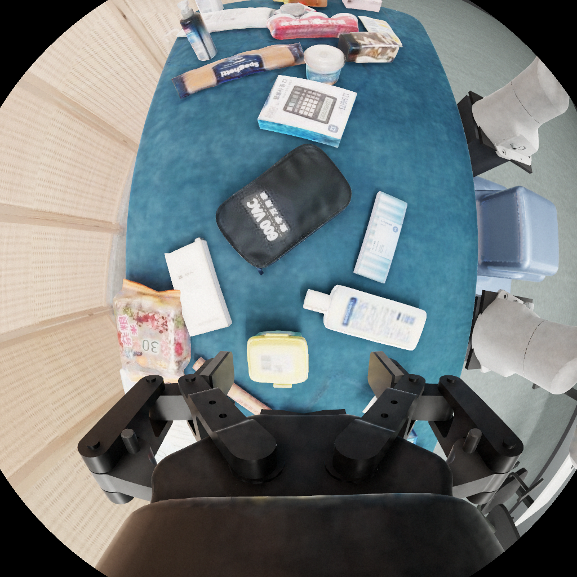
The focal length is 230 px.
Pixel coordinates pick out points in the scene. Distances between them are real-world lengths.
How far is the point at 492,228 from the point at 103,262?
1.681m

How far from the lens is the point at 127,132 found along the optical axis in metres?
0.856

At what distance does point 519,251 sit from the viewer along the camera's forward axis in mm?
342

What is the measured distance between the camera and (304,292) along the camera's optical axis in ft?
1.256

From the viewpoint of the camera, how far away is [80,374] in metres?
0.711

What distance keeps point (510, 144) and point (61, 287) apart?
1.686 m

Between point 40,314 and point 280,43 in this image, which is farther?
point 40,314

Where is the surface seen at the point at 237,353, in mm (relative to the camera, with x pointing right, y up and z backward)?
(-91, -116, -400)

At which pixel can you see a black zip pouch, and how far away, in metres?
[288, 184], 0.323 metres

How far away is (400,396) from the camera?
71 millimetres

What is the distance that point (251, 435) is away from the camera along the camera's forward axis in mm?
52

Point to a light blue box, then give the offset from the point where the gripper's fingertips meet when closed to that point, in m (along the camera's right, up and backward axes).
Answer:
(385, 235), offset (0.148, 0.134, -0.207)

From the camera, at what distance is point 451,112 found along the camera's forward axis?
1.067ft

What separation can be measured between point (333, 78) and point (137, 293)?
543 mm

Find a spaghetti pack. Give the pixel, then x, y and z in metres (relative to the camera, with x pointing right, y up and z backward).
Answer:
[260, 58], at (-0.057, 0.473, -0.314)

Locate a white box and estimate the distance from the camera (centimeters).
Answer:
[196,290], 36.7 centimeters

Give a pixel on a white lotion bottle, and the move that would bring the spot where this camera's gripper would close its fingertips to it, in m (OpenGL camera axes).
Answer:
(350, 302), offset (0.085, 0.026, -0.203)

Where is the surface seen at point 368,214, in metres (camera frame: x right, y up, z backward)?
(0.133, 0.123, -0.364)

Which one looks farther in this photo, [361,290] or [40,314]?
[40,314]

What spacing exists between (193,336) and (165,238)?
0.188m

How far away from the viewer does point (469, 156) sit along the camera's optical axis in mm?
336

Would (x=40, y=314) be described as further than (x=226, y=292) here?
Yes
